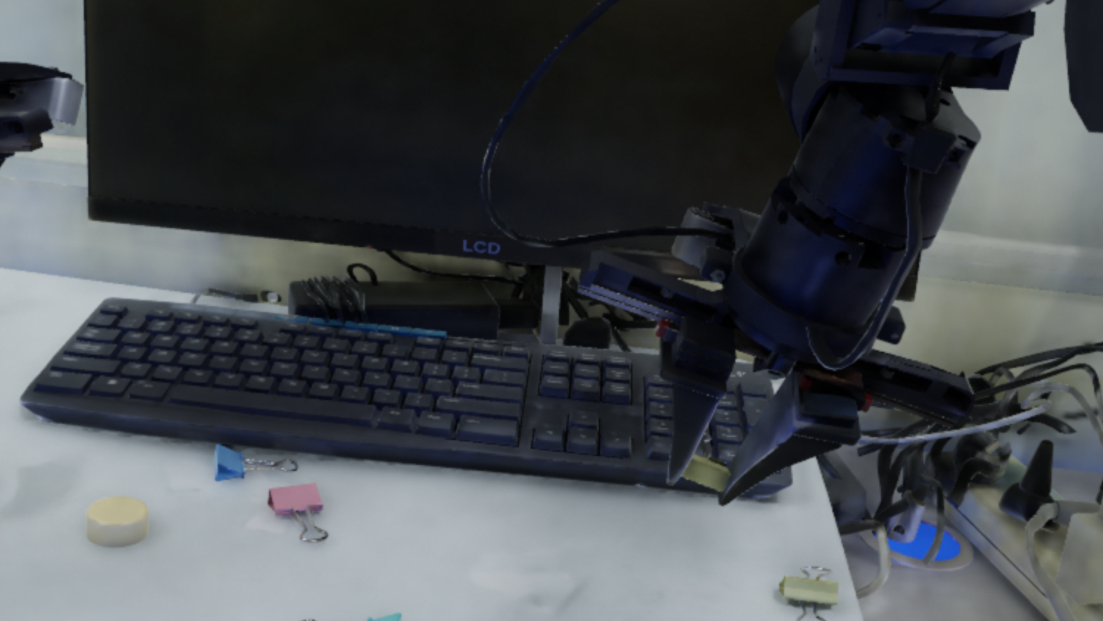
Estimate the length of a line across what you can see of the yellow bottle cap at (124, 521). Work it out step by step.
True size ≈ 3.0 cm
Opposite edges: (85, 521), (148, 521)
Size in pixels = 148 - 85 = 63 px
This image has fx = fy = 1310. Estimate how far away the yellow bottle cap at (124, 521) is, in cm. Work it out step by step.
Depth = focal length × true size / size in pixels = 1310 × 3.0 / 63 = 62.4 cm
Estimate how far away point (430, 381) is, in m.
0.79
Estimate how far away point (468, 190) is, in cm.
84.0
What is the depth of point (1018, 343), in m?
0.92
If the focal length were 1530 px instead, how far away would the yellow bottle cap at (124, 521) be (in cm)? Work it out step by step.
Depth = focal length × true size / size in pixels = 1530 × 3.0 / 63 = 72.9 cm
